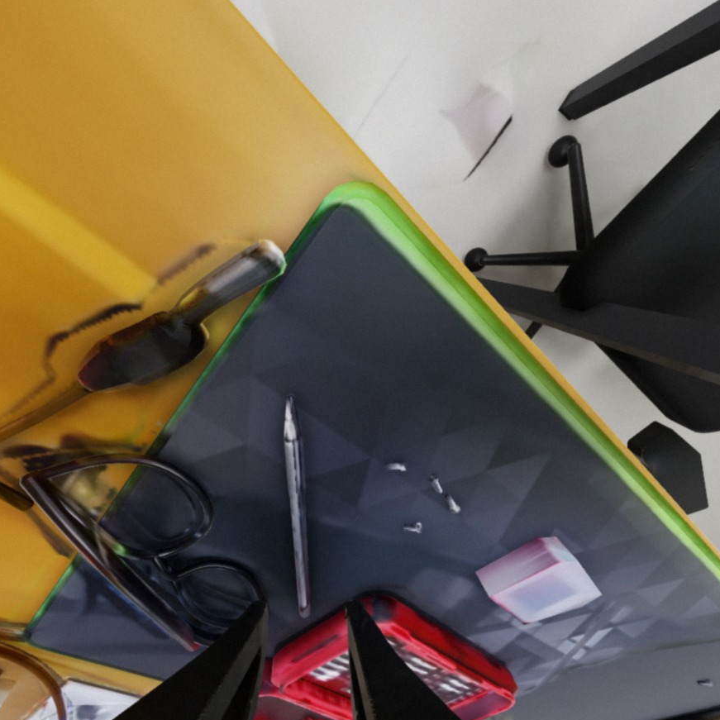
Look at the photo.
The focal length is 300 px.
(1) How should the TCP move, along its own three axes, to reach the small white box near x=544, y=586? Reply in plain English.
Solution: The gripper should go 128 mm to the right, 34 mm down and 58 mm forward.
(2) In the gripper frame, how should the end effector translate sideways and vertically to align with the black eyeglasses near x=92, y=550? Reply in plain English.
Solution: Aligning the claw with the black eyeglasses near x=92, y=550 in the gripper's frame takes 93 mm to the left and 11 mm up.
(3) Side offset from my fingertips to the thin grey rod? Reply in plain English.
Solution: 8 mm to the left, roughly.
